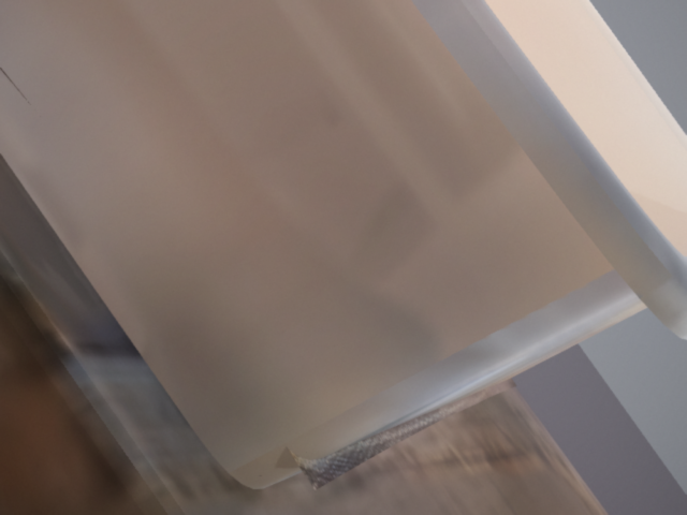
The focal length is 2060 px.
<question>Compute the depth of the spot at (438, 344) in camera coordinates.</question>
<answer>19.5 in</answer>
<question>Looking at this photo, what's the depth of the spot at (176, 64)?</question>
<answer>20.1 in</answer>
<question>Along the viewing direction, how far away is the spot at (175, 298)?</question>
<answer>20.3 in</answer>
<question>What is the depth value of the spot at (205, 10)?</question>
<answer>19.9 in</answer>
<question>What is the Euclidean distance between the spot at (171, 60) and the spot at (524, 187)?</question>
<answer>3.7 in</answer>
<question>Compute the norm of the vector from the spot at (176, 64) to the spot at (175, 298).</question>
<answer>2.3 in</answer>
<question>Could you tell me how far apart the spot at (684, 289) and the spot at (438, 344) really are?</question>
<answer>2.5 in</answer>
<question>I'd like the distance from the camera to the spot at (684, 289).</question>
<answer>18.4 in</answer>
